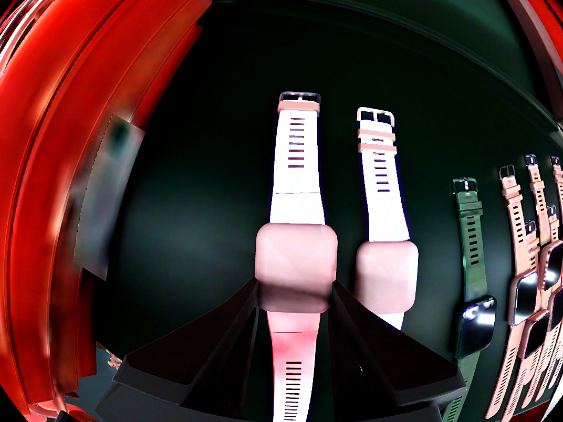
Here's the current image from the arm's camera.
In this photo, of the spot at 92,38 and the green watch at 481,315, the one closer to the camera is the spot at 92,38.
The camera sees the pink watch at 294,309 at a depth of 4.0 in.
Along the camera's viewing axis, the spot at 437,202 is 5.1 in out.
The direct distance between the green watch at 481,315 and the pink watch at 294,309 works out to 5.2 in.
